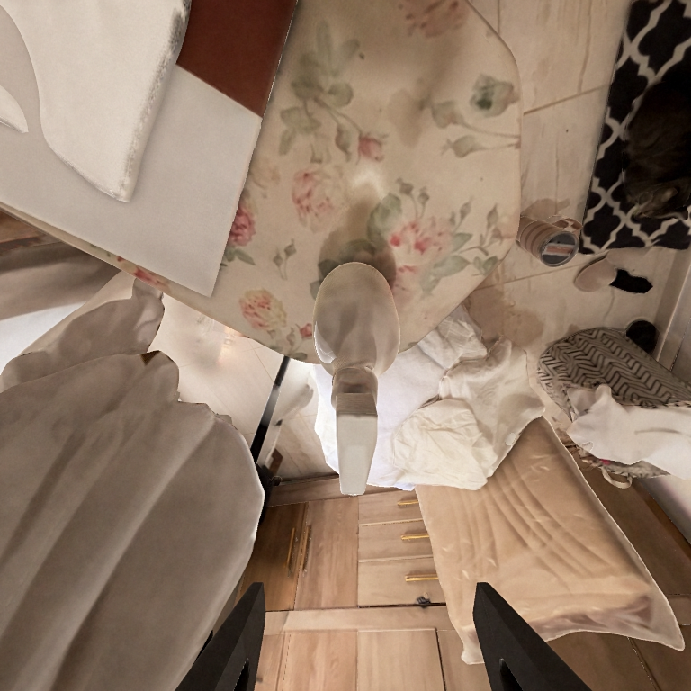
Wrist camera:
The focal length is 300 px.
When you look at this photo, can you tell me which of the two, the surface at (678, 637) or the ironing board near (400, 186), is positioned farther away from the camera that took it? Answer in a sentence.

Of the surface at (678, 637) and the ironing board near (400, 186), the camera is farther from the surface at (678, 637).

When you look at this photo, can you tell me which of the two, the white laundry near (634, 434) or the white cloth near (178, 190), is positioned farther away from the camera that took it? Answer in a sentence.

Of the white laundry near (634, 434) and the white cloth near (178, 190), the camera is farther from the white laundry.

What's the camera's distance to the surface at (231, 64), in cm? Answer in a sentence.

The camera sees the surface at (231, 64) at a depth of 23.0cm.

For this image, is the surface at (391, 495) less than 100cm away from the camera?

Nope.

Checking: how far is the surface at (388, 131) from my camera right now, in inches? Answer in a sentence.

The distance between the lens and the surface at (388, 131) is 9.9in.

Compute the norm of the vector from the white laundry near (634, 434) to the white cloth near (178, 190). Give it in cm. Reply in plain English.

Straight-line distance, the white laundry near (634, 434) to the white cloth near (178, 190): 144.3cm.

